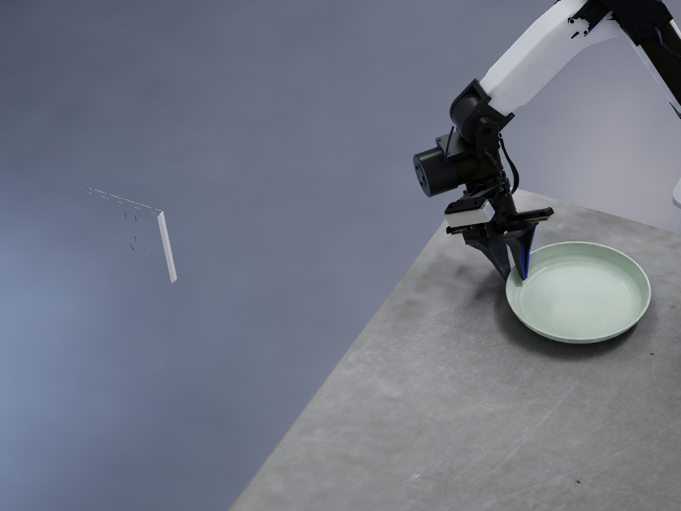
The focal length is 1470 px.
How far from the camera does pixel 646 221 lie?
10.710ft

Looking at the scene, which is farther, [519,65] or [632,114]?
[632,114]

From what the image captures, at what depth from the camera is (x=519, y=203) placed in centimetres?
218.3

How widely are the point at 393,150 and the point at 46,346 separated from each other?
966 millimetres

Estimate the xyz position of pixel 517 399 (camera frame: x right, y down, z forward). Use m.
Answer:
(0.229, 0.186, 1.895)

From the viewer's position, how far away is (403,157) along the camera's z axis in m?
3.504

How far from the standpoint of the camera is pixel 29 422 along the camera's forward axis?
295.9cm

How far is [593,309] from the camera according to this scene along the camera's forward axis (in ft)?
6.562

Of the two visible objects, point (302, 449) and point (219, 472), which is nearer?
point (302, 449)

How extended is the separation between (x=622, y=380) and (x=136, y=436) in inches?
50.42

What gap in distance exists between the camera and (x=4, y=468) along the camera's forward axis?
113.08 inches

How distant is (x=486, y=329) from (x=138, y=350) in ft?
4.141

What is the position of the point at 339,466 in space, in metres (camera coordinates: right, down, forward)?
(-0.001, 0.263, 1.835)

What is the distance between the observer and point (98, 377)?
3038 millimetres

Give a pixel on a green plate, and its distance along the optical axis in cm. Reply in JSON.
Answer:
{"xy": [582, 297], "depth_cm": 201.9}

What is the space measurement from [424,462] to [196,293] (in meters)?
1.448

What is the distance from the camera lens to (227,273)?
3245mm

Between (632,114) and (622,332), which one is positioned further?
(632,114)
